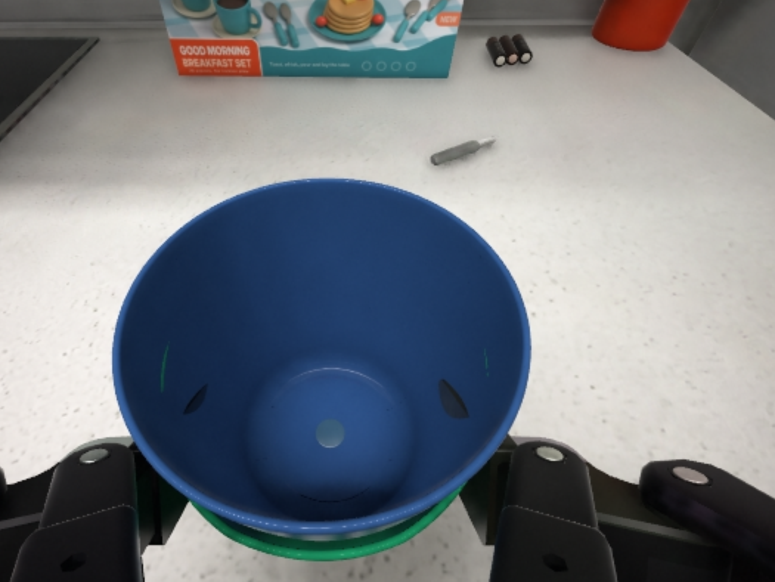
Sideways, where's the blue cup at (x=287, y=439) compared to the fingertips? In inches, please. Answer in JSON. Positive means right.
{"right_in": -0.5}

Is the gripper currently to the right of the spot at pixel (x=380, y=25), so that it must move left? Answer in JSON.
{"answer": false}

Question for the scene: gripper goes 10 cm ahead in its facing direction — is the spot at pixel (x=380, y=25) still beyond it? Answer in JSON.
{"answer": true}

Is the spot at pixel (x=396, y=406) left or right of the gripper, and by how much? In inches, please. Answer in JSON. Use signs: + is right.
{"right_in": 0.9}

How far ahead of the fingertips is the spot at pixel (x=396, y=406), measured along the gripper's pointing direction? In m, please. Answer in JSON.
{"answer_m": 0.015}

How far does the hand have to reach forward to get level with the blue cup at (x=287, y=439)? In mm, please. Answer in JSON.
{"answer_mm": 8}

